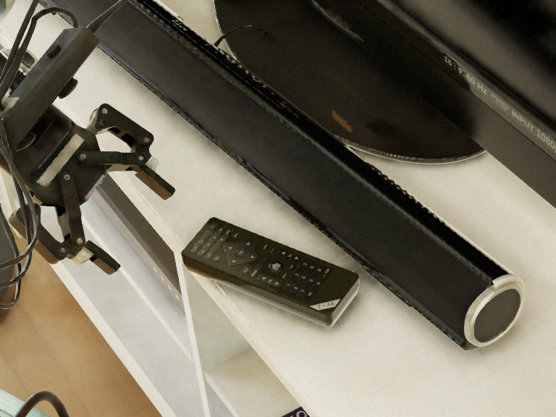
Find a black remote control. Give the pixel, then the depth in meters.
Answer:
(234, 247), 1.538 meters

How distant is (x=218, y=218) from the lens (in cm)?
156.6

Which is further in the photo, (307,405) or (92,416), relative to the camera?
(92,416)

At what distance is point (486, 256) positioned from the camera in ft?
4.70

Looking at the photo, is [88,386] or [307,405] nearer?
[307,405]

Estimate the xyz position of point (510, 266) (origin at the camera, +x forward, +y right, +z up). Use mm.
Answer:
(1527, 210, -53)

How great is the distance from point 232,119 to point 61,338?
0.82 meters

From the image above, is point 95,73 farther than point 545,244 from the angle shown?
Yes

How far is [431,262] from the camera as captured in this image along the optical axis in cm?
144.1

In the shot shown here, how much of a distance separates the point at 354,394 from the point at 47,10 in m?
0.42

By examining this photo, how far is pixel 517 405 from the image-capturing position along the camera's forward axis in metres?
1.42

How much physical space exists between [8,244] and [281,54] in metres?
0.81

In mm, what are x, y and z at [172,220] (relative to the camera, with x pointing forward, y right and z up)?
(1605, -100, -11)

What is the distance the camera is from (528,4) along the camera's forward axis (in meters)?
1.40

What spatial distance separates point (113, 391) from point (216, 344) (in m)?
0.47

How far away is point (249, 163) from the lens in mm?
1602

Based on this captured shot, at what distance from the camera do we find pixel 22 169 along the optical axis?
1.50 m

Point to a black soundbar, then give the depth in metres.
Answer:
[229,108], 1.605 metres

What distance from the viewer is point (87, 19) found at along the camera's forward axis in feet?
5.75
